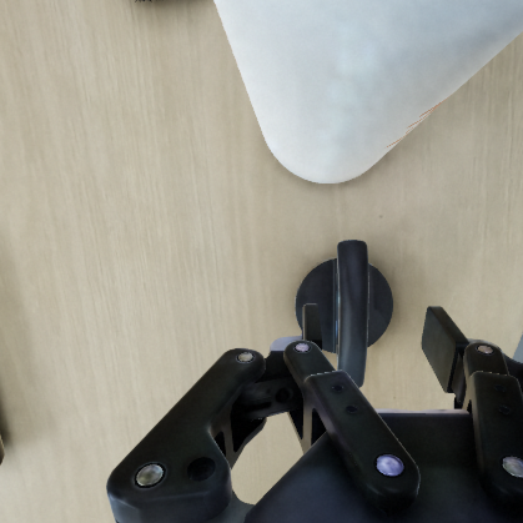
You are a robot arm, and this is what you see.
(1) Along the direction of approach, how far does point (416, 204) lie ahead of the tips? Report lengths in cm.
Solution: Approx. 11 centimeters.
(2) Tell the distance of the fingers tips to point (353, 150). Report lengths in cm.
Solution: Approx. 7 centimeters.
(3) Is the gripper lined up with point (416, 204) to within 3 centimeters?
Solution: No.
